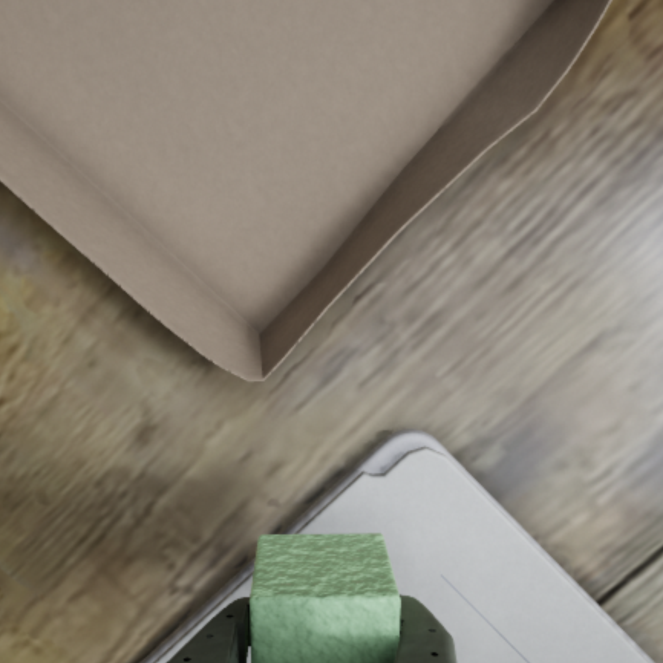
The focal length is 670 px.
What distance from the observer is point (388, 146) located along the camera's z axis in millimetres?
214

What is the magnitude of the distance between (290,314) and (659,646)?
0.602 ft

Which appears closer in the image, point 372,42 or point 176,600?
point 372,42

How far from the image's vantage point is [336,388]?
0.23 m

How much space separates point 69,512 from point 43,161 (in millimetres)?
119

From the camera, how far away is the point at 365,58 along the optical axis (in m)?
0.21

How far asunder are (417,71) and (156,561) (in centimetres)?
18.6

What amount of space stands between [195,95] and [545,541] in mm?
191

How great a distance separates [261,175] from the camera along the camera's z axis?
0.21m

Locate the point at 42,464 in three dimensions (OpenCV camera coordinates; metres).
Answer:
(-0.102, 0.047, 0.228)

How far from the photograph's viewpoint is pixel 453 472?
219 millimetres

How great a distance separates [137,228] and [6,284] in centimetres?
4.9

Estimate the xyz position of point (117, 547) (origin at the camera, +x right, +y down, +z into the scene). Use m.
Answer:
(-0.078, 0.078, 0.233)

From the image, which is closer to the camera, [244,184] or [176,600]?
[244,184]

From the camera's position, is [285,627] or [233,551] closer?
[285,627]

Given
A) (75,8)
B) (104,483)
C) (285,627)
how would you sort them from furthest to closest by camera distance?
(104,483)
(75,8)
(285,627)

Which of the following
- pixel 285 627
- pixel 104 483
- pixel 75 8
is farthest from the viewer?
pixel 104 483

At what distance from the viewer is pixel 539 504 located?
9.21 inches

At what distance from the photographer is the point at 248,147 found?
0.21 metres

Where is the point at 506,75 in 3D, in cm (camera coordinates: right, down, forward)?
(5.1, -7.5, 20.5)

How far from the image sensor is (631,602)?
240 mm

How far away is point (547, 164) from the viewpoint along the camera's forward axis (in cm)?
21.9

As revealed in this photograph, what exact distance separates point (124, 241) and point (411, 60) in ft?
0.34
